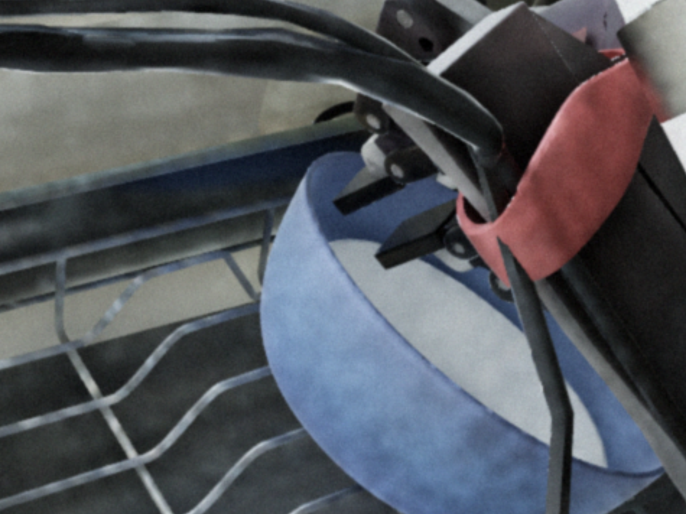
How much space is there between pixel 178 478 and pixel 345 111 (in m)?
0.243

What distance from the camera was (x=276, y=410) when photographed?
0.677m

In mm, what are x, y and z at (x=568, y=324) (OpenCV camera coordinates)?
(54, 16, 386)

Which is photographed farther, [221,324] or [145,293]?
[145,293]

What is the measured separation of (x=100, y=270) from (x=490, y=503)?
0.202 m

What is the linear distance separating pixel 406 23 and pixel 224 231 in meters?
0.216

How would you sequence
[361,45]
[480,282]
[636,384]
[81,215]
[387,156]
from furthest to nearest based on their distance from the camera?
[480,282], [81,215], [387,156], [636,384], [361,45]

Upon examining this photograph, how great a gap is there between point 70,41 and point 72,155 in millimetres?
419

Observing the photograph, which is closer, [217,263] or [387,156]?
[387,156]

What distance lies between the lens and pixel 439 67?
1.219ft

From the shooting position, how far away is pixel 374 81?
34.8 centimetres

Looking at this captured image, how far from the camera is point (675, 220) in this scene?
0.383m

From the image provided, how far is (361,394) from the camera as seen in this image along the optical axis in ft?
1.728

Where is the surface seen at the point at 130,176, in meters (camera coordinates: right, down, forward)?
(-0.080, -0.030, 0.616)

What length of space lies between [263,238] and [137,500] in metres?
0.122

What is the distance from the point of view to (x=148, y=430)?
65.5 centimetres

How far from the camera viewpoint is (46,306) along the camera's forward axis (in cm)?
72.3

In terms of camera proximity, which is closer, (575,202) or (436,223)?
(575,202)

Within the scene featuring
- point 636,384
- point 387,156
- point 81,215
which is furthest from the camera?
point 81,215

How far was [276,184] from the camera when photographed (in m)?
0.673

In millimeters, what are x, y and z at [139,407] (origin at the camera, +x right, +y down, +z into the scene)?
(-82, 61, 662)

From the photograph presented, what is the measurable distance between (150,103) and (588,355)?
41.9cm

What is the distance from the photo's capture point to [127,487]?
2.079ft
